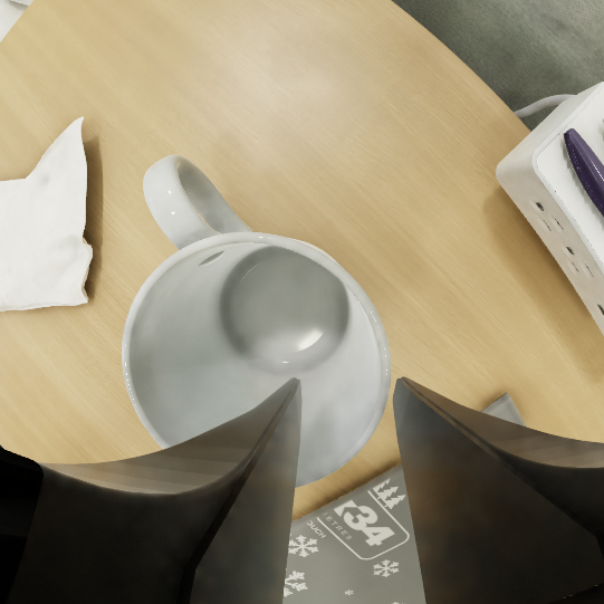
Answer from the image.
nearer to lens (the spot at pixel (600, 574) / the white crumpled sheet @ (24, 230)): The spot at pixel (600, 574)
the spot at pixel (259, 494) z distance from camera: 52 millimeters
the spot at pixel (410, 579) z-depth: 271 millimeters
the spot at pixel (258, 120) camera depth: 227 millimeters
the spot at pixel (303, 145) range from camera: 229 millimeters
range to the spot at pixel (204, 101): 227 millimeters
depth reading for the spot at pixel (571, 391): 246 millimeters
